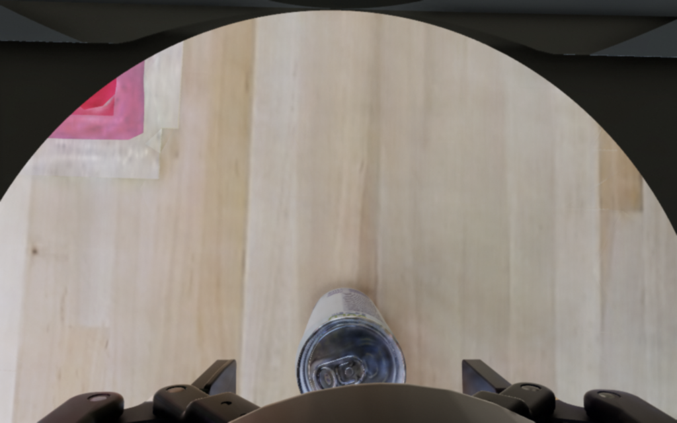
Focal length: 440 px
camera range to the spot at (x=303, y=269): 0.337 m
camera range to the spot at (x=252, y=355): 0.332 m
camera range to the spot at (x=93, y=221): 0.338 m
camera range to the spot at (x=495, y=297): 0.337 m
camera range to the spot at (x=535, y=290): 0.338 m
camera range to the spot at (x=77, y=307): 0.334 m
